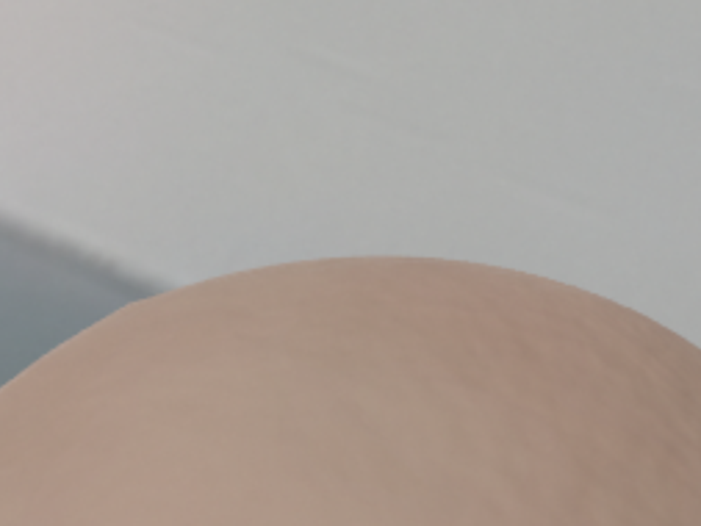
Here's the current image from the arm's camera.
[request] Does the surface at column 297, row 496 sit beyond the 0.04 m mark from the camera? True or false?
[reply] True
[request] What's the distance to the surface at column 450, row 314 from the camera position, in metres?
[reply] 0.097 m
[request] How far is the surface at column 563, row 372 from me, looking through this camera, in metres?
[reply] 0.094 m
[request] Give me the depth of the surface at column 101, row 436. Use metres.
[reply] 0.091 m
[request] Distance of the surface at column 231, row 411 from the lens, in metres?
[reply] 0.089 m
